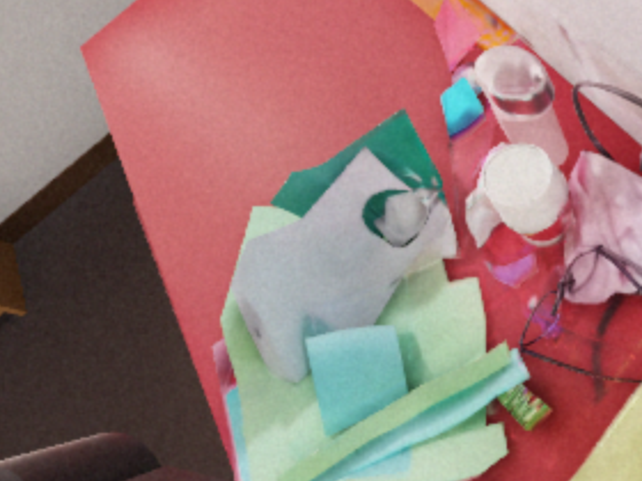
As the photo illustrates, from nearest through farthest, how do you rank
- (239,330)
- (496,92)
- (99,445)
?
(99,445)
(496,92)
(239,330)

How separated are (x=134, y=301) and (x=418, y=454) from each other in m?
1.60

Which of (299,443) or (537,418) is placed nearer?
(537,418)

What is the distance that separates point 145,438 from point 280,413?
1.24 meters

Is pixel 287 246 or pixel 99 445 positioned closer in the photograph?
pixel 99 445

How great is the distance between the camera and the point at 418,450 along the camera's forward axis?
661 mm

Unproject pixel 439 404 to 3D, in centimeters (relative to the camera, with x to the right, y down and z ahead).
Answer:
(13.0, 17.7, 66.2)

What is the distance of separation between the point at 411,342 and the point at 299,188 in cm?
22.7

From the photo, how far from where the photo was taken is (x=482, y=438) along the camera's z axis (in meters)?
0.62

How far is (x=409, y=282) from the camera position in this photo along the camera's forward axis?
737 mm

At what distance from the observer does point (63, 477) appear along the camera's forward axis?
1.366ft

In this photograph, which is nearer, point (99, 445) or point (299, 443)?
point (99, 445)

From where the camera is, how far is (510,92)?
56.3 cm

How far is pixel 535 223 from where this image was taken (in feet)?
1.94

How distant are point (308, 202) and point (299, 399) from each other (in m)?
0.24

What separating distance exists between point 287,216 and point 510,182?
1.247 ft

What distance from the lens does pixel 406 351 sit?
70.9 centimetres

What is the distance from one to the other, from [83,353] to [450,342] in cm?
170.8

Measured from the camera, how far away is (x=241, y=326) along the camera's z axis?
85.4cm

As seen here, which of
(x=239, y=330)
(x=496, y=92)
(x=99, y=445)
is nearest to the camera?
(x=99, y=445)

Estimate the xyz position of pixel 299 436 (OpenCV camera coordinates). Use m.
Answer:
(-0.017, 0.224, 0.751)

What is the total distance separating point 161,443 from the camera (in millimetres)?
1857

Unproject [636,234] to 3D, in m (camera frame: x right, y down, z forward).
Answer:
(0.317, -0.003, 0.560)
